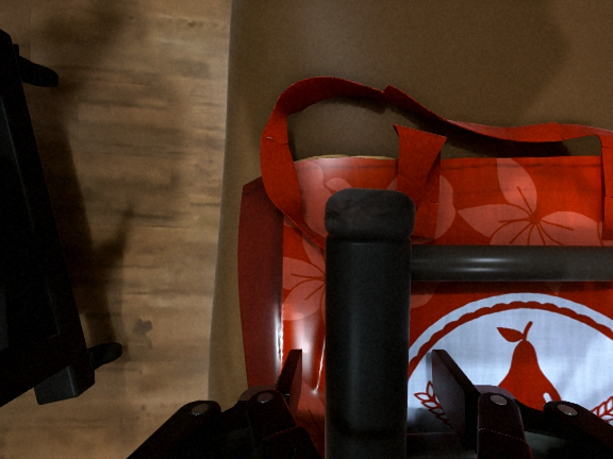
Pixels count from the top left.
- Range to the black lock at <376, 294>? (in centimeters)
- 11.5 centimetres
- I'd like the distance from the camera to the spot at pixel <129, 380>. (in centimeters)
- 68.5 centimetres
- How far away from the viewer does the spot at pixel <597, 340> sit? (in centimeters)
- 13.5 centimetres
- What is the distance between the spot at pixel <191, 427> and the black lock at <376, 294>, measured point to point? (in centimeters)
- 7.5 centimetres
